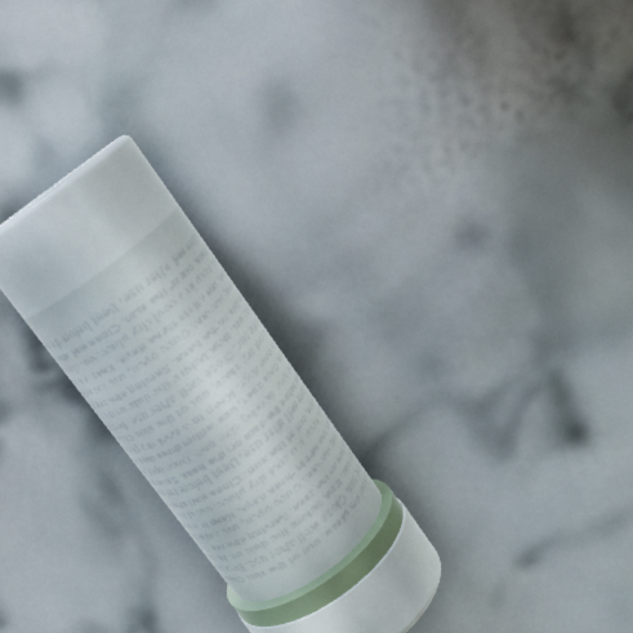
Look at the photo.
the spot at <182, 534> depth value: 196 mm
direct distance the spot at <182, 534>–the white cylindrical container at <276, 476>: 42 mm
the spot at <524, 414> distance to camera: 194 mm
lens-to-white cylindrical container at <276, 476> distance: 161 mm
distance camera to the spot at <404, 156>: 180 mm
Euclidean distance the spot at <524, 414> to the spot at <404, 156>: 50 mm
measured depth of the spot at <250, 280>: 184 mm
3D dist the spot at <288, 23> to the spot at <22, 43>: 42 mm
